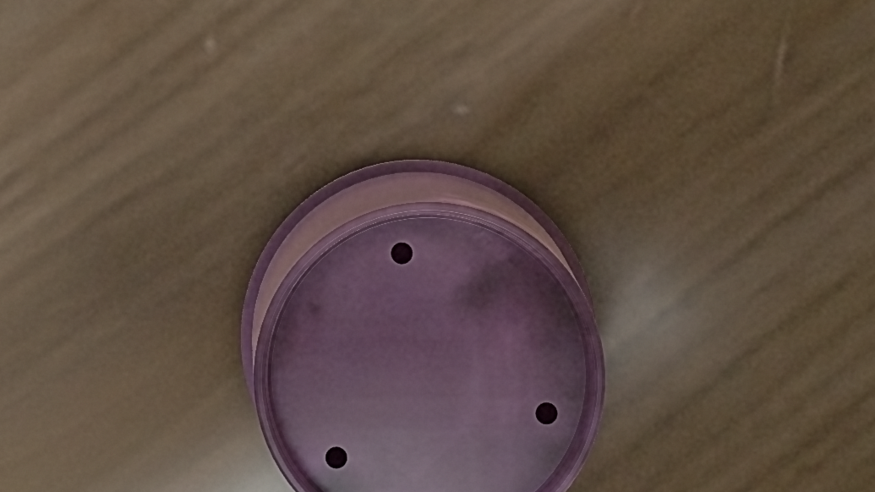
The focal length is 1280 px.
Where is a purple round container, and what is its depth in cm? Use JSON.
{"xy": [472, 350], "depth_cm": 18.2}
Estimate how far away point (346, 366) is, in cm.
18.3
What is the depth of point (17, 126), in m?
0.22
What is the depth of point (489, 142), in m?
0.22
